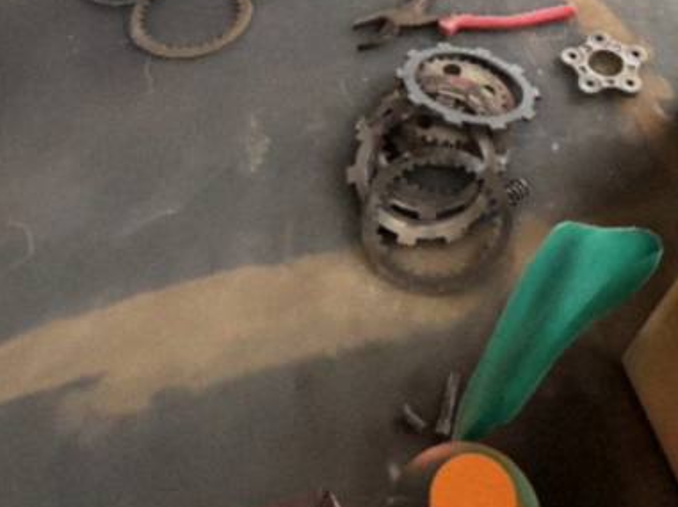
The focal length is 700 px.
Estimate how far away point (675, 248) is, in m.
0.516
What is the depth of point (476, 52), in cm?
61.2
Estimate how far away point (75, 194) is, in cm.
54.5
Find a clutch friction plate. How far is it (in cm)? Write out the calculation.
Location: (442, 205)
Endpoints: (386, 204), (476, 198)
Size in pixels = √((476 - 386)² + (204 - 198)²) = 90 px
Physical size ≈ 6.8 cm
Distance = focal length × physical size / size in pixels = 700 × 6.8 / 90 = 52.9 cm
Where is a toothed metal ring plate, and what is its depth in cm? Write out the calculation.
Location: (435, 285)
Endpoints: (361, 219), (512, 219)
Size in pixels = 512 - 361 = 151 px
Physical size ≈ 11.1 cm
Distance = focal length × physical size / size in pixels = 700 × 11.1 / 151 = 51.5 cm
